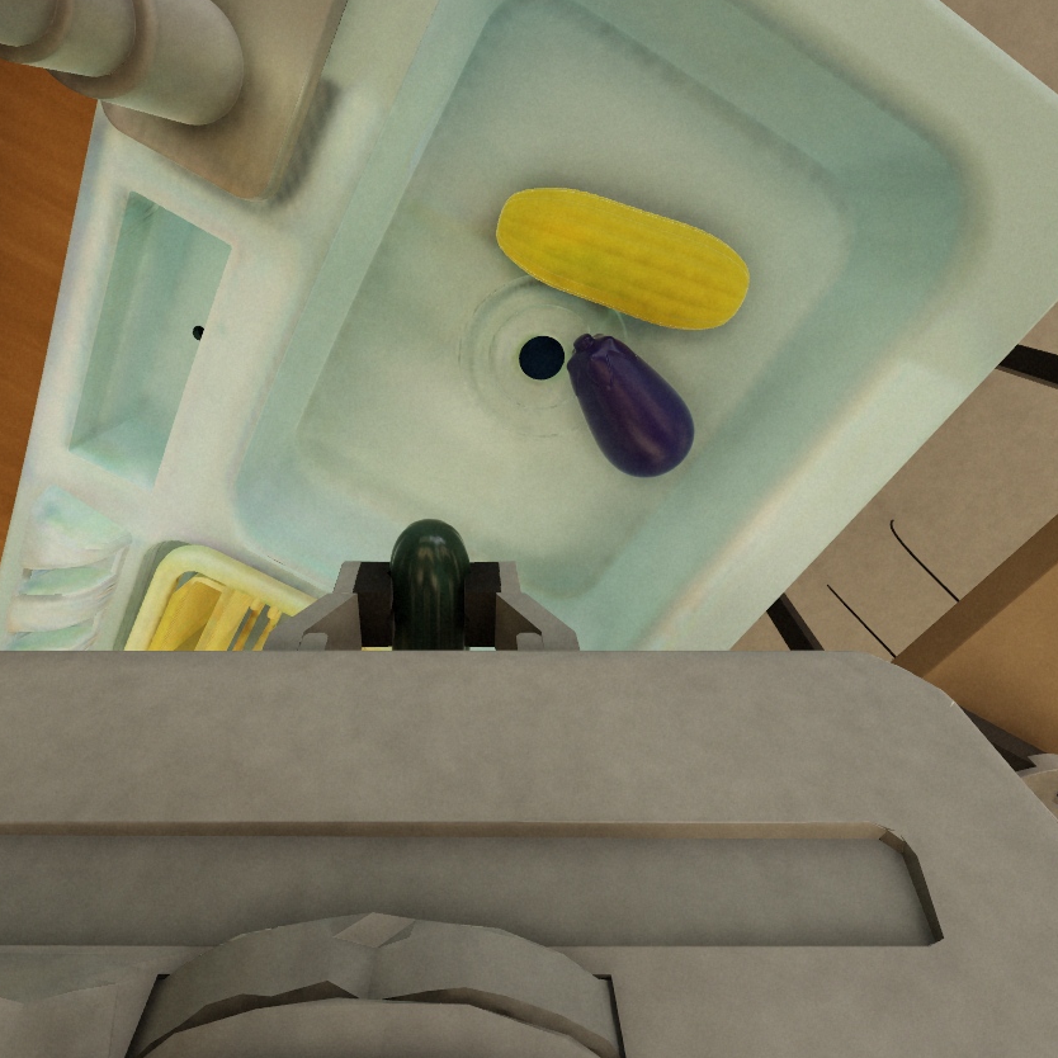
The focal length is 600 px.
**Measure the yellow corn at (x=640, y=249) for me, longest side. Give it in inches. Just the number.**
3.4

**Measure the purple eggplant at (x=632, y=437) for me, longest side. Give it in inches. Just the number.**
2.2

**Can I get the width of the purple eggplant at (x=632, y=437), in inches? Just the number.**
1.3

